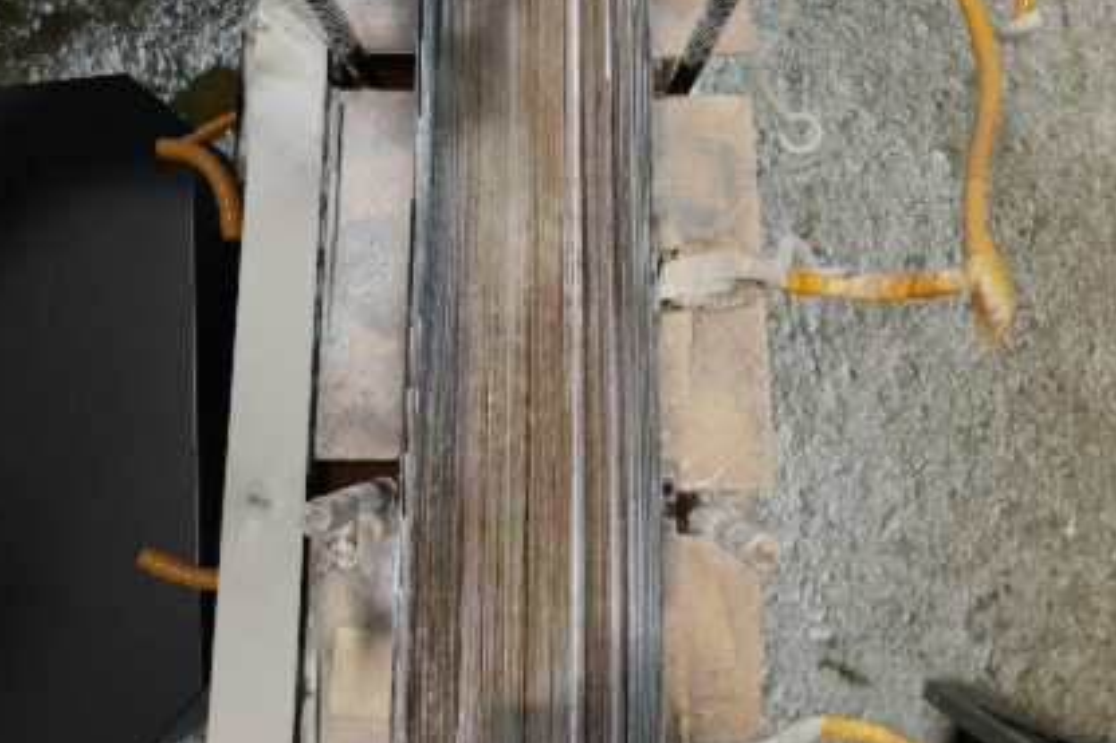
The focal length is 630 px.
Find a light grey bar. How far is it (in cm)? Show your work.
Location: (272, 261)
Edges: (228, 458), (305, 464)
Span in the image = sqrt((305 - 228)**2 + (464 - 458)**2) = 77 px
True span ~ 3.3 cm
Distance = focal length * true span / span in the image = 630 * 3.3 / 77 = 27.0 cm
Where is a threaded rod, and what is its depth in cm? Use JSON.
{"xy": [725, 529], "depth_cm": 21.0}
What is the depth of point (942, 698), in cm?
68.3
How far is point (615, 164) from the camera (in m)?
0.226
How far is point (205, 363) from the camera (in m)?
0.549
